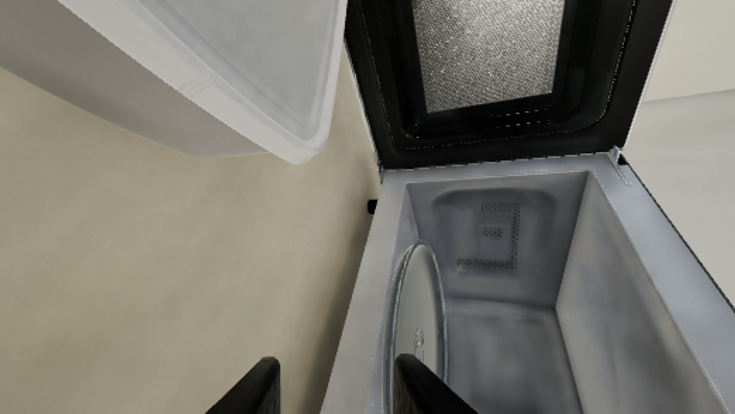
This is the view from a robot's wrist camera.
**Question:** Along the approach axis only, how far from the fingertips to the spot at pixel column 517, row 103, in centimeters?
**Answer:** 19.8 centimeters

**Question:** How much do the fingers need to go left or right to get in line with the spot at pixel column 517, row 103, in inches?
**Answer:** 6.9 inches to the right

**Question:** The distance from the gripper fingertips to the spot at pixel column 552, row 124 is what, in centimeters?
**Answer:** 30.1 centimeters

